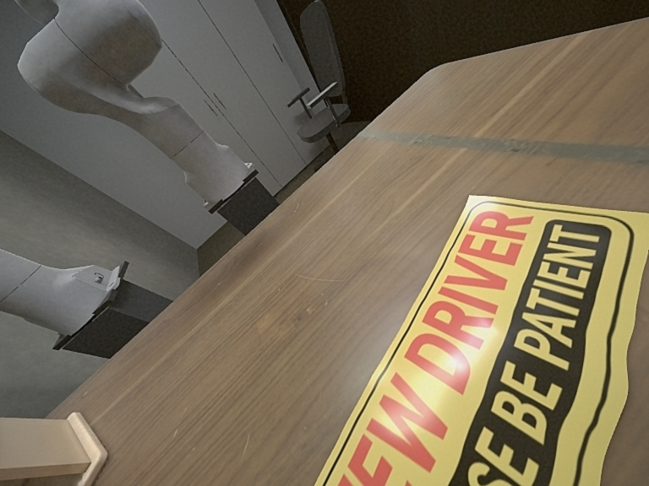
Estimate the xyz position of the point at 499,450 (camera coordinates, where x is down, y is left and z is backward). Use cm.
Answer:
(10.3, -8.7, -10.5)

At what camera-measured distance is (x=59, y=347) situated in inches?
20.71

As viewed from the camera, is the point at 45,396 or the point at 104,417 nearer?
the point at 104,417

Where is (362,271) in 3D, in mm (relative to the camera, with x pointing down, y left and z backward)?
(29, -38, -215)

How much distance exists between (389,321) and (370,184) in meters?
0.192

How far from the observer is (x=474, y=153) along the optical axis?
236 mm

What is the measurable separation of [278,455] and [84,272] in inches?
29.36

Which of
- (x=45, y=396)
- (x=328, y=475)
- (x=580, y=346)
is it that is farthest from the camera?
(x=45, y=396)

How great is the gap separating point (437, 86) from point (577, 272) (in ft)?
1.248

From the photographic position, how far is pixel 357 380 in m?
0.158

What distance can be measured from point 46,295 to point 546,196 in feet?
2.909

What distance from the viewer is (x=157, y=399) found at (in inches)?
9.85

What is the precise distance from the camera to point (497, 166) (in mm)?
210

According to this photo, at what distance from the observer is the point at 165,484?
183 mm

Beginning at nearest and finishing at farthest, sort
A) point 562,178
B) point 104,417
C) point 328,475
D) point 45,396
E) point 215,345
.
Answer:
point 328,475, point 562,178, point 215,345, point 104,417, point 45,396

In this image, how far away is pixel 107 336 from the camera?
562 mm

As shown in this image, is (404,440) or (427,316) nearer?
(404,440)

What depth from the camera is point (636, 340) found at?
0.107 m

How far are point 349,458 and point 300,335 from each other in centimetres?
9.5

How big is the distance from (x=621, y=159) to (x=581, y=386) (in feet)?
0.570

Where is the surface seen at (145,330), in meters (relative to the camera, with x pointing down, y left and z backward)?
(0.151, 0.308, -0.365)

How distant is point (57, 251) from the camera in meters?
1.244

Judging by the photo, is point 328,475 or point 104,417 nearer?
point 328,475
